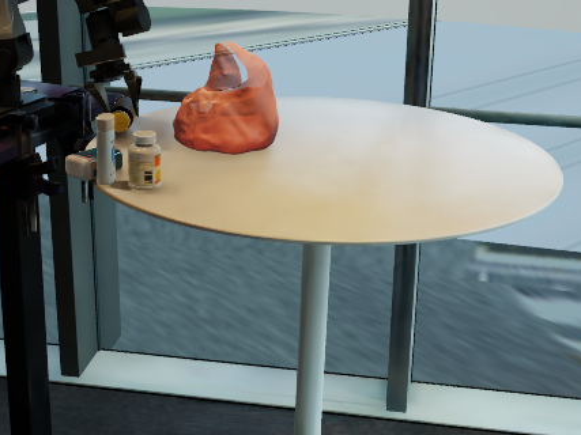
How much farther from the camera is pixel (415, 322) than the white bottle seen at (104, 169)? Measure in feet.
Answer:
Along the viewing axis, pixel (415, 322) lies beyond the white bottle seen at (104, 169) by 4.6 feet.
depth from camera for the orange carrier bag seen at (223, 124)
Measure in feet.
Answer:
The depth of the orange carrier bag seen at (223, 124) is 6.8 feet.
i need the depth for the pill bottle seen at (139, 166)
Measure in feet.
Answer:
The estimated depth of the pill bottle seen at (139, 166) from the camera is 6.1 feet.
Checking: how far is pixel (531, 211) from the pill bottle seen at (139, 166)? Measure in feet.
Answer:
Pixel (531, 211) and the pill bottle seen at (139, 166) are 2.2 feet apart.
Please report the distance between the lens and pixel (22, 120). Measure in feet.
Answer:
Along the camera's viewing axis, pixel (22, 120) is 7.0 feet out.
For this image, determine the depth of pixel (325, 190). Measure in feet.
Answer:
From the lens, pixel (325, 190) is about 6.3 feet away.
